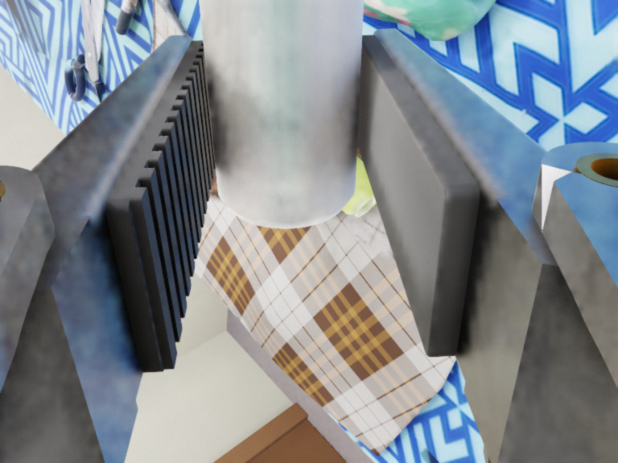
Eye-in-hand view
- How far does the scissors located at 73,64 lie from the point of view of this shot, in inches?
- 20.6 inches, roughly.
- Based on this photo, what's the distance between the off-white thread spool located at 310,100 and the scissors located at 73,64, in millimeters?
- It comes to 502 millimeters.
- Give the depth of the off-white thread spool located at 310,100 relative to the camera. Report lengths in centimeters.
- I'd estimate 8.8 centimeters.
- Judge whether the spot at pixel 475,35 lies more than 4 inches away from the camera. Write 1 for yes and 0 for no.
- 1
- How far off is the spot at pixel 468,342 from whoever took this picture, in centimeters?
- Somewhere near 5.6 centimeters.
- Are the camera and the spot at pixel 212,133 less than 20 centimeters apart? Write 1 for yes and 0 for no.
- 1
